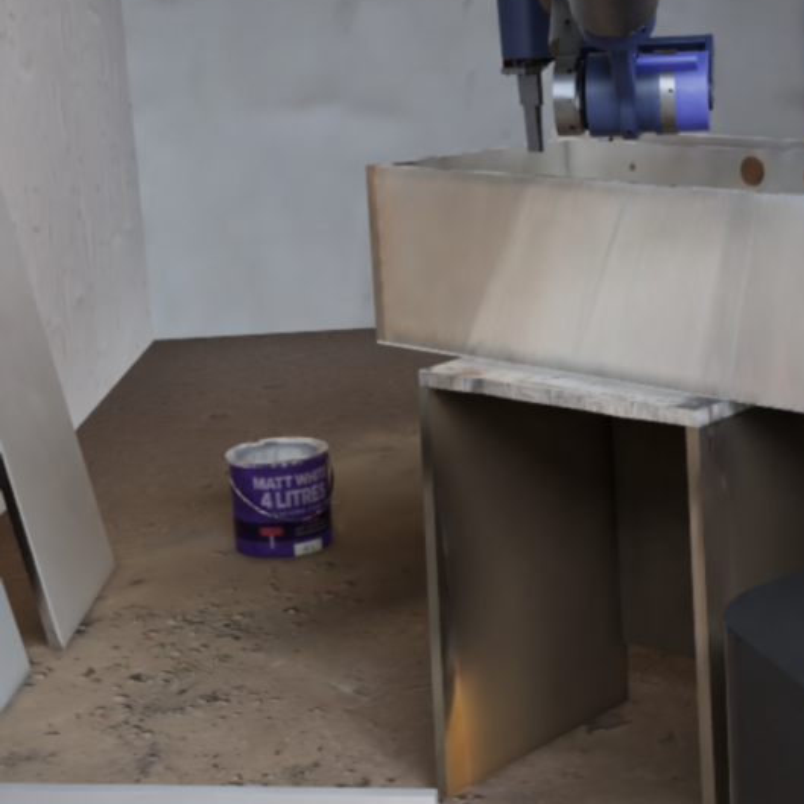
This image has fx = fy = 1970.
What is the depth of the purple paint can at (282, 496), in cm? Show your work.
Real size ≈ 17.5 cm
Endpoints: (231, 498), (331, 496)
Size in pixels = √((331 − 231)² + (498 − 496)²) = 100 px
Depth = focal length × real size ÷ size in pixels = 1970 × 17.5 ÷ 100 = 344.8 cm
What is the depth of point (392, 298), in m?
2.469
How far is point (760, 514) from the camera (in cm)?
217.0
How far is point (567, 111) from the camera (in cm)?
181.2
